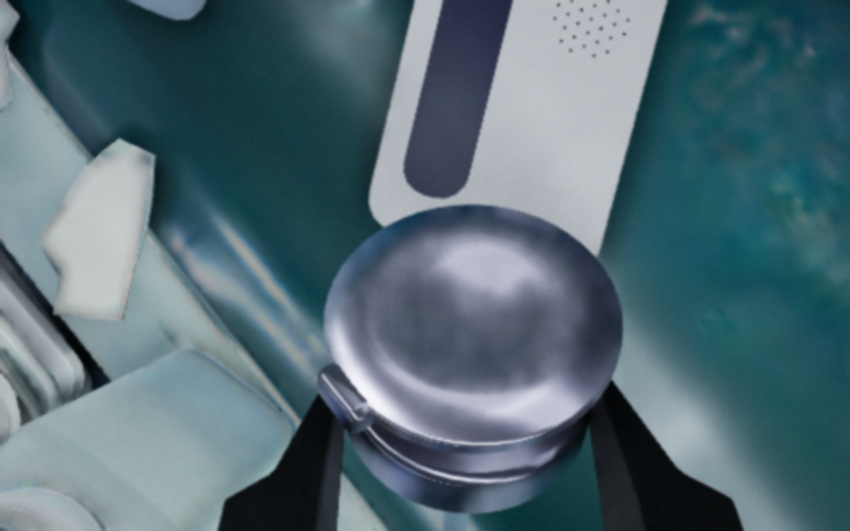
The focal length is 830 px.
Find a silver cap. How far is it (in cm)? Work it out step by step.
Location: (414, 336)
Edge pixels: (372, 472), (563, 230)
Size in pixels = √((563 - 372)² + (472 - 230)²) = 308 px
True size ≈ 4.6 cm
Depth = focal length · true size / size in pixels = 830 · 4.6 / 308 = 12.4 cm
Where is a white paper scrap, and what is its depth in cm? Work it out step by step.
Location: (117, 198)
Edge pixels: (69, 316), (116, 139)
Size in pixels = √((116 - 69)² + (316 - 139)²) = 183 px
True size ≈ 6.6 cm
Depth = focal length · true size / size in pixels = 830 · 6.6 / 183 = 29.9 cm
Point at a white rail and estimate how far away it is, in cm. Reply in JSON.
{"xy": [123, 347], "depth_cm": 29.8}
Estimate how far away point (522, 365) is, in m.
0.11
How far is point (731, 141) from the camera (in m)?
0.27
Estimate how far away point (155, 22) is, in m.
0.30
